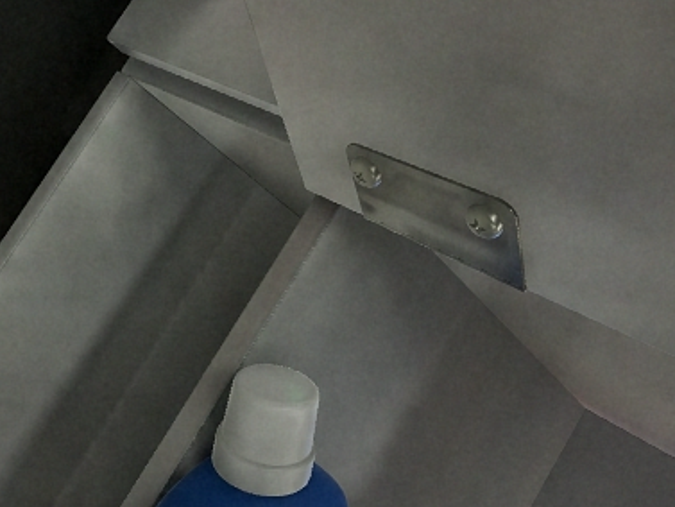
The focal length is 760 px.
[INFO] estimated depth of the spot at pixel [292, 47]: 6 inches.
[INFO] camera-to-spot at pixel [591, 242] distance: 6 inches.
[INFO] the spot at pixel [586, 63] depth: 5 inches.
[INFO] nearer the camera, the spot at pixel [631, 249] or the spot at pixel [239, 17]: The spot at pixel [631, 249].
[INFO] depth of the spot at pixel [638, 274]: 5 inches.
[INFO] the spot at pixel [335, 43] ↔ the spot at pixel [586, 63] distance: 2 inches.
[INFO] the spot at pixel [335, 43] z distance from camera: 6 inches.
